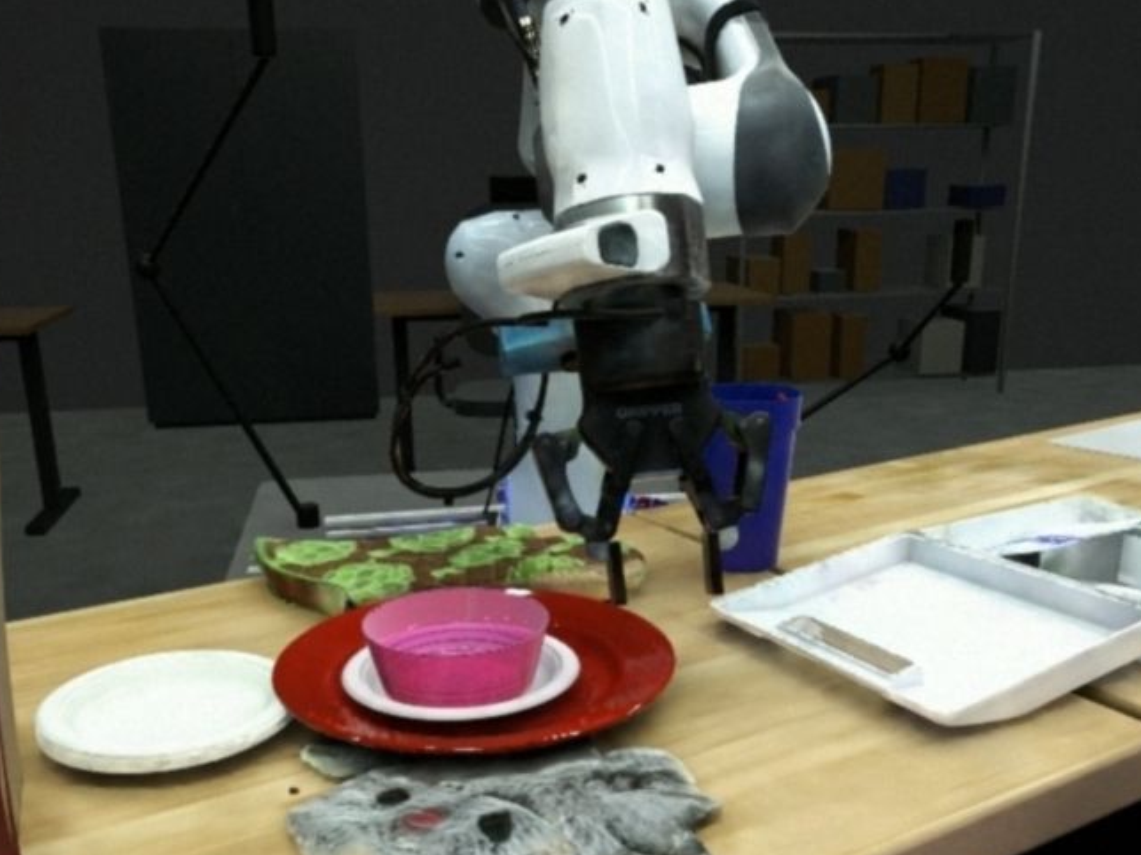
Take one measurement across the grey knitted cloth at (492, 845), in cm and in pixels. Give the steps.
True size ≈ 20.2 cm
Endpoints: (298, 848), (702, 843)
Size in pixels = √((702 − 298)² + (848 − 843)²) = 404 px
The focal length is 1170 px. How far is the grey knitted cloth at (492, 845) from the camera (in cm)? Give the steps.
Distance from the camera = focal length × true size ÷ size in pixels = 1170 × 20.2 ÷ 404 = 58.5 cm
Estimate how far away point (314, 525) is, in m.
1.65
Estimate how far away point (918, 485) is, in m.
1.26
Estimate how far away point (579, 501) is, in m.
1.35
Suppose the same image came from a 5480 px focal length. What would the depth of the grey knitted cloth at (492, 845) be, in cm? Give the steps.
Distance from the camera = focal length × true size ÷ size in pixels = 5480 × 20.2 ÷ 404 = 274.0 cm
